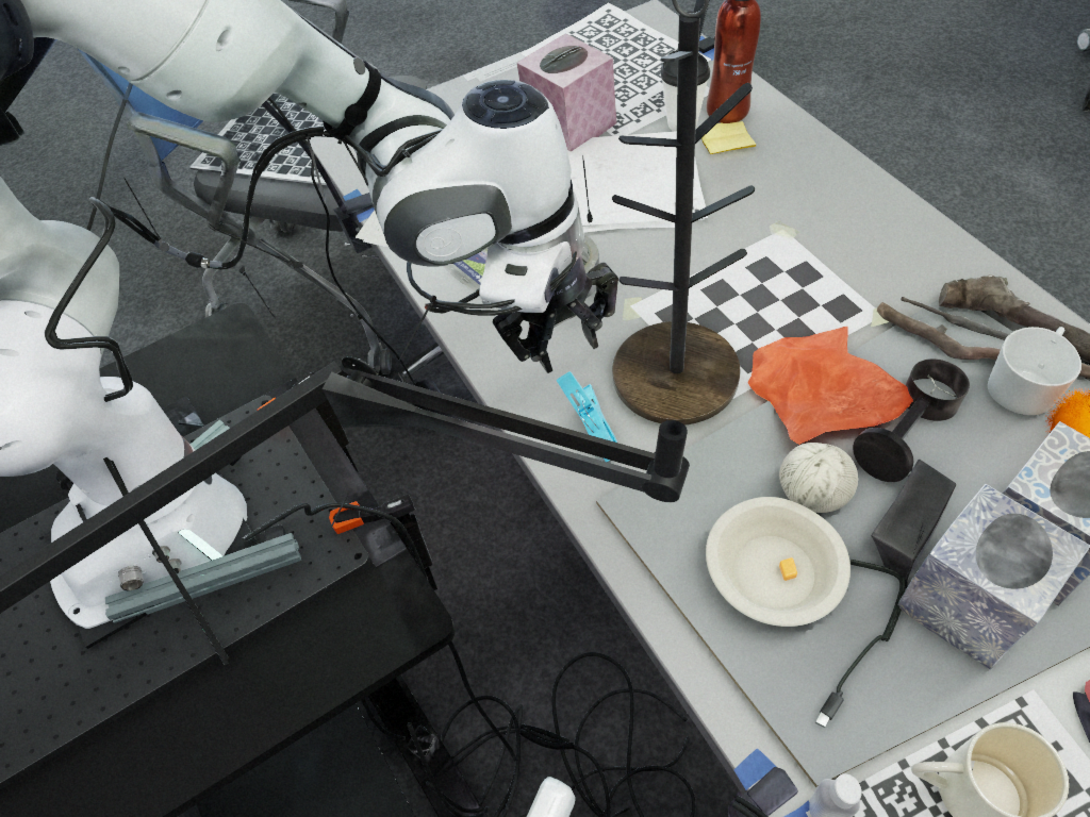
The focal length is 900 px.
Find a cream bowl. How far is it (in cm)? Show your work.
Pixel: (739, 563)
Edge pixels: (711, 528), (844, 595)
Apparent size = sqrt((844 - 711)^2 + (595 - 528)^2) = 149 px
Physical size ≈ 15.8 cm
Depth = focal length * physical size / apparent size = 900 * 15.8 / 149 = 95.4 cm
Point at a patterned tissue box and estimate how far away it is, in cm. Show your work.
Pixel: (1004, 562)
Edge pixels: (947, 642), (1035, 512)
Apparent size = sqrt((1035 - 947)^2 + (642 - 512)^2) = 157 px
Physical size ≈ 16.6 cm
Depth = focal length * physical size / apparent size = 900 * 16.6 / 157 = 95.2 cm
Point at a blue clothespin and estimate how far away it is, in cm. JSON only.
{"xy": [598, 426], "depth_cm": 113.8}
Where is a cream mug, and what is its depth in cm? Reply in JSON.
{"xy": [1014, 770], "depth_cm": 88.6}
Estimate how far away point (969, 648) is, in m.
0.952
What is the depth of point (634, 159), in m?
1.491
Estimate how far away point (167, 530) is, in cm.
96.1
